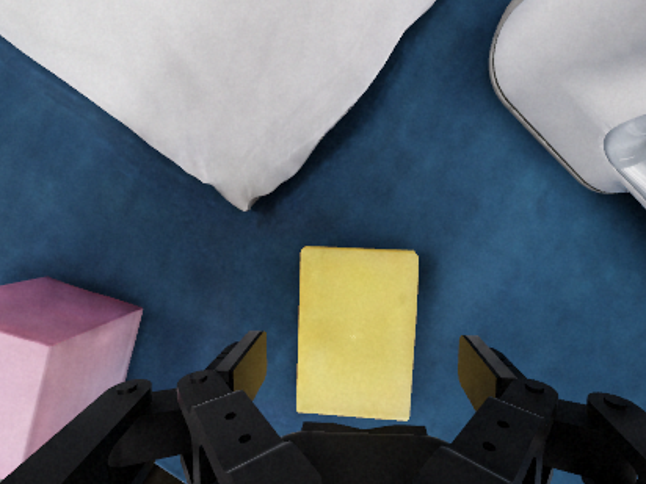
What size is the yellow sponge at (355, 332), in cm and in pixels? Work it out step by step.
Physical size: about 10.0 cm
Edges: (352, 416), (360, 247)
Size in the image = sqrt((360 - 352)^2 + (416 - 247)^2) = 169 px
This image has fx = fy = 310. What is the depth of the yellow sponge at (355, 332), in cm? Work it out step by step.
Depth = focal length * physical size / size in the image = 310 * 10.0 / 169 = 18.3 cm
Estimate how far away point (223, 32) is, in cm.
18.0
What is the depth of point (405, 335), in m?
0.179
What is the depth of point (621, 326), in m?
0.203
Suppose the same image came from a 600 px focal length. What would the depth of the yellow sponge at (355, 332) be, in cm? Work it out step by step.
Depth = focal length * physical size / size in the image = 600 * 10.0 / 169 = 35.5 cm
